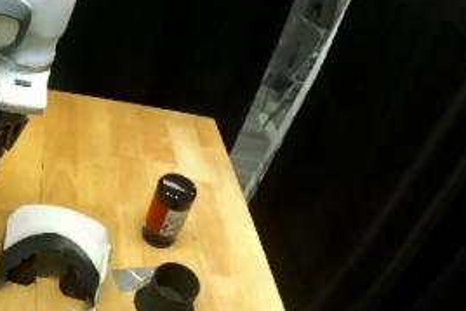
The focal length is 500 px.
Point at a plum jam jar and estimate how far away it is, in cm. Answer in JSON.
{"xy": [181, 191], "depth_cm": 84.7}
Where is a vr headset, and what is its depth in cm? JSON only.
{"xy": [19, 228], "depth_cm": 75.2}
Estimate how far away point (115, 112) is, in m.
1.21
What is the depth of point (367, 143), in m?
1.10
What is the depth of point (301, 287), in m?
1.30
